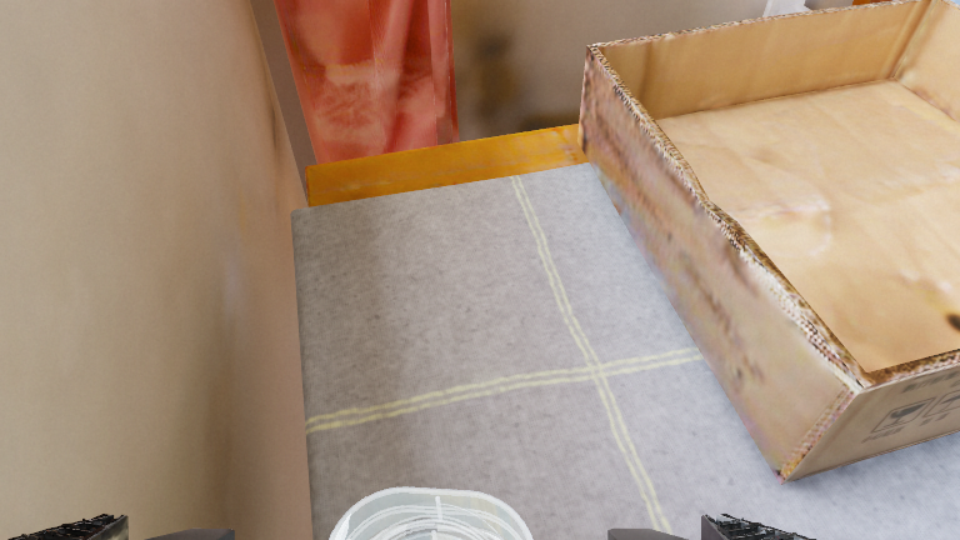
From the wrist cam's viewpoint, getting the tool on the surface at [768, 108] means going up.
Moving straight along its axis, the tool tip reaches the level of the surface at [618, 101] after 0.186 metres.
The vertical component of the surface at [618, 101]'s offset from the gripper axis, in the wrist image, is 0.152 metres up.
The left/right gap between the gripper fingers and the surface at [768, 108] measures 0.209 metres to the right.
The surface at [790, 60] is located 0.393 metres from the end effector's fingertips.
